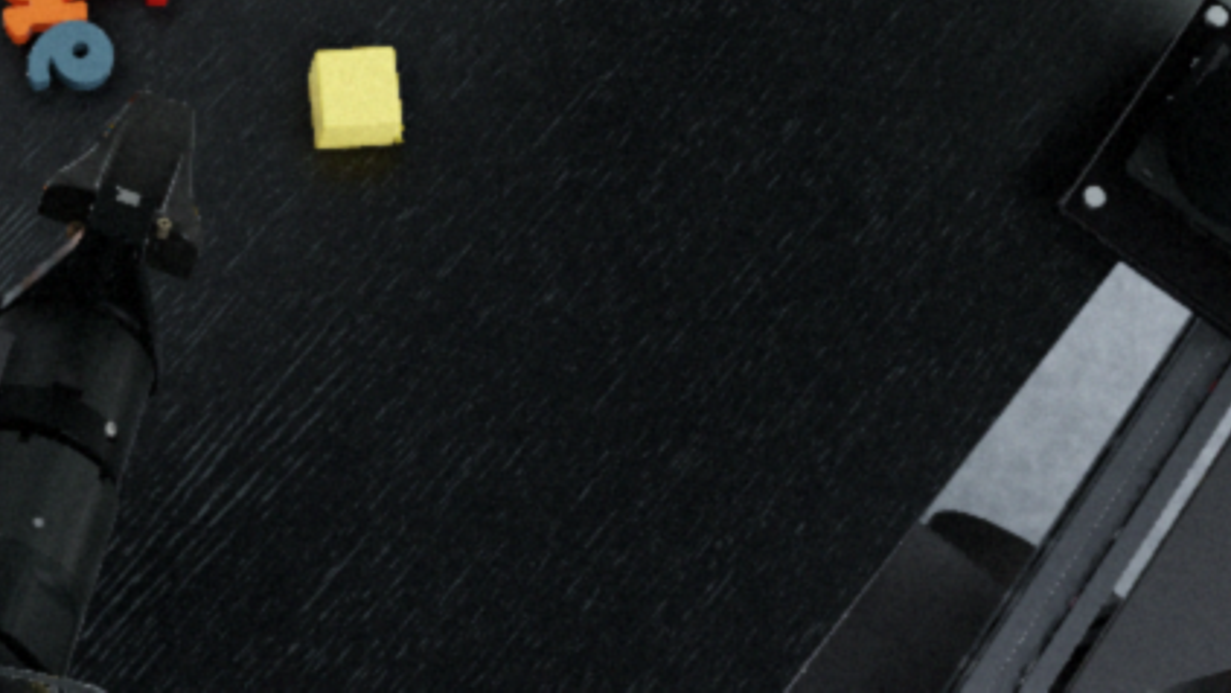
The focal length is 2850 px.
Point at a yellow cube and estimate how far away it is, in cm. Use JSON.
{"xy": [341, 112], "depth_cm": 121.2}
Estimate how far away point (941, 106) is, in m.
1.265
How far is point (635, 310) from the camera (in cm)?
122.6
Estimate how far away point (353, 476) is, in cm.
119.6
